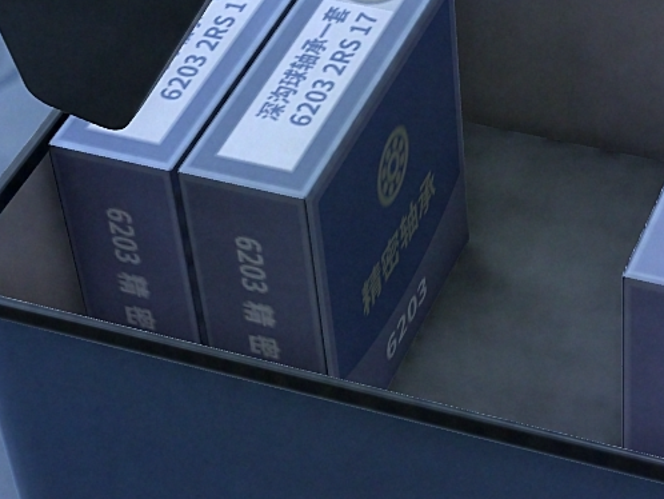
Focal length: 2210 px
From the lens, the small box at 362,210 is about 10 inches away.
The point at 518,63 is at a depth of 12 inches.
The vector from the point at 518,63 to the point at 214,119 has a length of 3 inches.
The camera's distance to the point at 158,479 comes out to 10 inches.
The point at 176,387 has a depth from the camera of 9 inches.
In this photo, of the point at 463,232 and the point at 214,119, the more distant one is the point at 463,232.
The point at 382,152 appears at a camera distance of 10 inches.
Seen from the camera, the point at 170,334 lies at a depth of 10 inches.
